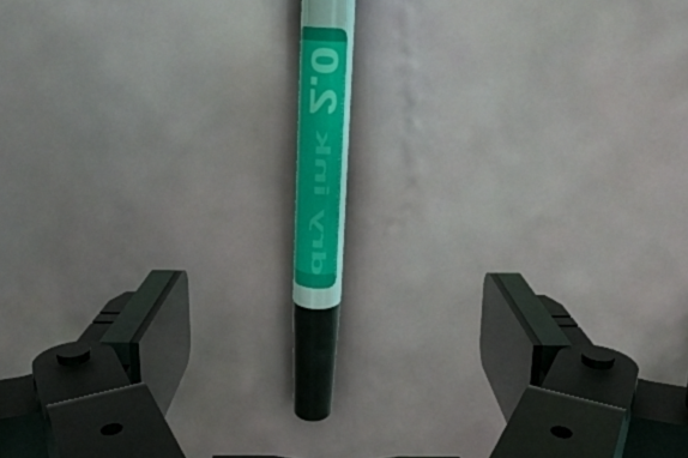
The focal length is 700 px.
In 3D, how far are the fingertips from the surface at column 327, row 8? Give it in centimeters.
9.8 centimeters
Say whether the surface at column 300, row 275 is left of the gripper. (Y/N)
Y
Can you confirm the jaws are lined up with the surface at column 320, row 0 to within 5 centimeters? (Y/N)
N
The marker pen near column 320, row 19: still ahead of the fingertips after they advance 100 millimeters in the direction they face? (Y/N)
N
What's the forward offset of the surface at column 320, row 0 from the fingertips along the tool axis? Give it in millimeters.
73 millimeters
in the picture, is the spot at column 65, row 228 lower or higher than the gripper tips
higher
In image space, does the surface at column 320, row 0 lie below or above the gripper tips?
above
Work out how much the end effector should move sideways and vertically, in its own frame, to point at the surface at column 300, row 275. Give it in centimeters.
left by 1.2 centimeters / down by 2.1 centimeters
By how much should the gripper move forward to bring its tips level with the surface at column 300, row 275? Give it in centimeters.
7.7 centimeters
